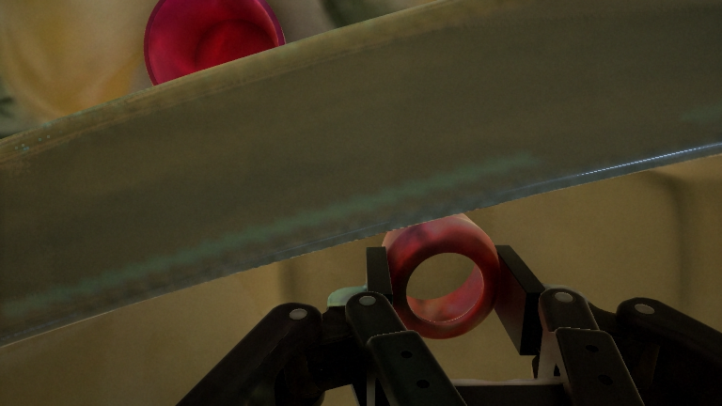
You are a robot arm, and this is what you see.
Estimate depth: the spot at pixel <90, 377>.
The depth is 4.1 in.
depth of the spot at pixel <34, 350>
Roughly 3.4 in.
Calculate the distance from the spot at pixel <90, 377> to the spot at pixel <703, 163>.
Around 7.8 in.
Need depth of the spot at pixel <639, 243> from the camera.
I'd estimate 8.7 in.
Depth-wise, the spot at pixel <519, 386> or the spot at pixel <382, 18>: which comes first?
It looks like the spot at pixel <382, 18> is nearer.
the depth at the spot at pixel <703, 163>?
It's 6.3 in away.
